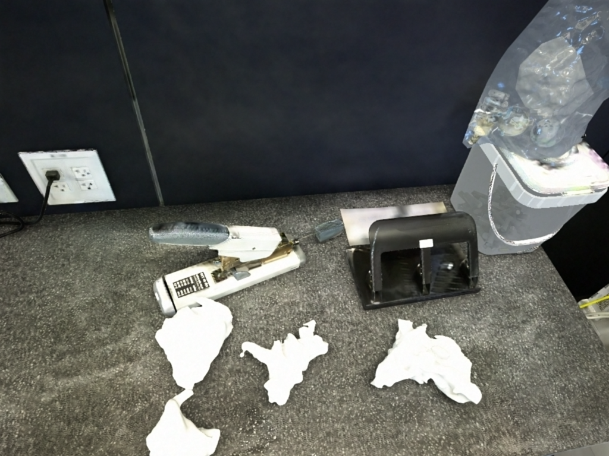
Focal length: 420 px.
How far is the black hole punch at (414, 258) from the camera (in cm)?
85.9
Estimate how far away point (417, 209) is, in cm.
104.6
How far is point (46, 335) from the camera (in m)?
0.771
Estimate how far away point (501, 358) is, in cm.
82.7
